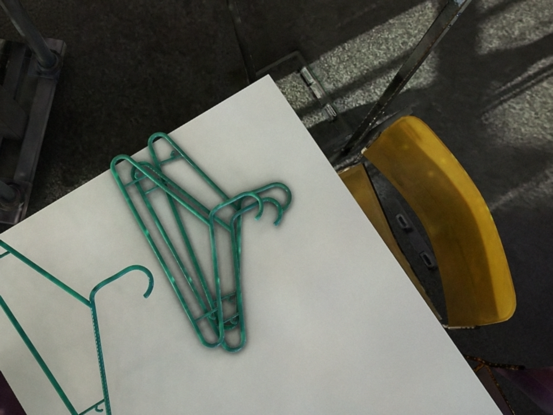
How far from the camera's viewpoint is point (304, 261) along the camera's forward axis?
121.5 centimetres

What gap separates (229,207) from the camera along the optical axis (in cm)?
122.2

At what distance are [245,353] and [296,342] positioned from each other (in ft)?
0.330

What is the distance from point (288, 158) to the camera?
125.2cm

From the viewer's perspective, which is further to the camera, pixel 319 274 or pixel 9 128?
pixel 9 128

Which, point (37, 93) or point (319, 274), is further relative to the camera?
point (37, 93)

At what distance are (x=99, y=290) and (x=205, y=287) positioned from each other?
0.203 meters

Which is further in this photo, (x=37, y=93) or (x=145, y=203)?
(x=37, y=93)

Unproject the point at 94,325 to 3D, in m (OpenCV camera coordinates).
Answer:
(-0.306, 0.198, 1.027)

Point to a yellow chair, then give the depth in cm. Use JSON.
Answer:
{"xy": [464, 273], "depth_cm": 137.2}

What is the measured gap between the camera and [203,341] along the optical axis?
1.147 m

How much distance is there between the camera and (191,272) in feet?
3.908

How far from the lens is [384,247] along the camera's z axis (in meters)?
1.235

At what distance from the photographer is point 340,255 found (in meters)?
1.224

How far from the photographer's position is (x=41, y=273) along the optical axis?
1.005m

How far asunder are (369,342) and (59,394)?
0.575m

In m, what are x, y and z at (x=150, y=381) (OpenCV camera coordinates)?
(-0.236, 0.327, 1.147)

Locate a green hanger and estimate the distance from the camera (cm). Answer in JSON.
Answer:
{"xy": [95, 328], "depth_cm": 102.7}

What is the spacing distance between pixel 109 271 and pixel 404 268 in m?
0.767
